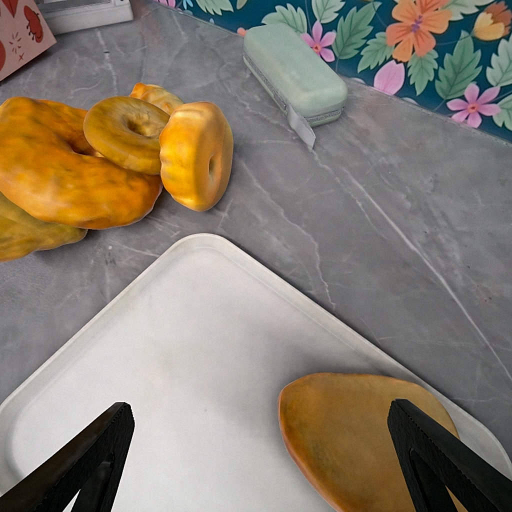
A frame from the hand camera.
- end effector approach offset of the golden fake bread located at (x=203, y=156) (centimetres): 17.1
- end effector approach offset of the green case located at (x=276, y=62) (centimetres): 33.2
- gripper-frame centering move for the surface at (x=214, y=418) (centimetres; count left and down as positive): (3.2, 9.5)
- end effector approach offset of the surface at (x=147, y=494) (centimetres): 3.6
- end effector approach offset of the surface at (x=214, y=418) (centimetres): 6.9
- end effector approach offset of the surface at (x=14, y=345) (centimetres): 10.2
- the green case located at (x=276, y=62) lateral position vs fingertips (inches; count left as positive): -1.0
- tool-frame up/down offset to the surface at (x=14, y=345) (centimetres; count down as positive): 5.7
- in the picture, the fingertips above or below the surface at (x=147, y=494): above
